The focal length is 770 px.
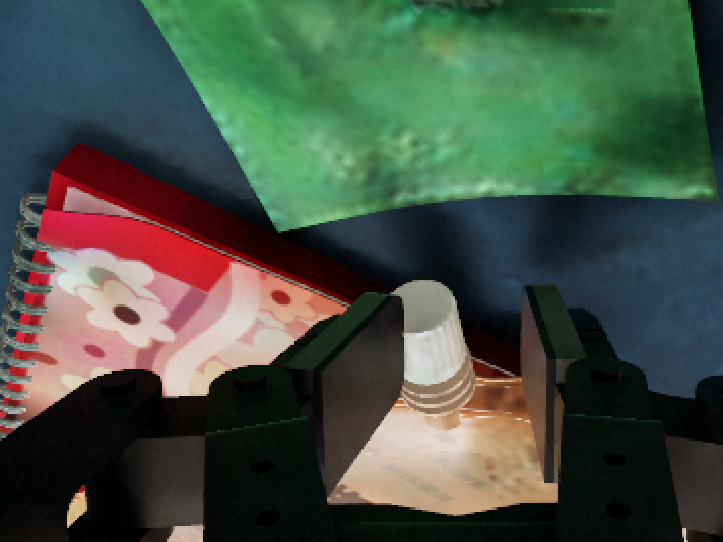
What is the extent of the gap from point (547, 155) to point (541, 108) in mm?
13

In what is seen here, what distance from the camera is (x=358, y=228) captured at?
17.5 cm

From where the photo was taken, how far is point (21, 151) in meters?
0.179

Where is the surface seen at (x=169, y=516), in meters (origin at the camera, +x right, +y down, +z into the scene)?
(-0.027, 0.034, 0.121)

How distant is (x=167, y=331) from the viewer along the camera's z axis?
199 mm

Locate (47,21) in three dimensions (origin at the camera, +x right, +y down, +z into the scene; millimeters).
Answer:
(-61, -50, 154)

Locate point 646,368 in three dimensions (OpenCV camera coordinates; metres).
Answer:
(0.070, 0.024, 0.184)

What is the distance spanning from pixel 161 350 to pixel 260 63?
0.089 metres

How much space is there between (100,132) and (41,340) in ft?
0.216

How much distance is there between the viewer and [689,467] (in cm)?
10.8

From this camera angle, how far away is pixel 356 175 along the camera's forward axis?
161 millimetres

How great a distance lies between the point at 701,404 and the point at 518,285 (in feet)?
0.234

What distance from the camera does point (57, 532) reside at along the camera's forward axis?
103 millimetres

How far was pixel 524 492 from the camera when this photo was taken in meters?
0.199

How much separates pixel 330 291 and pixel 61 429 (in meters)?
0.076

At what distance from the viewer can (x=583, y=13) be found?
4.36 inches

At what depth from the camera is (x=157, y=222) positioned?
0.573 feet
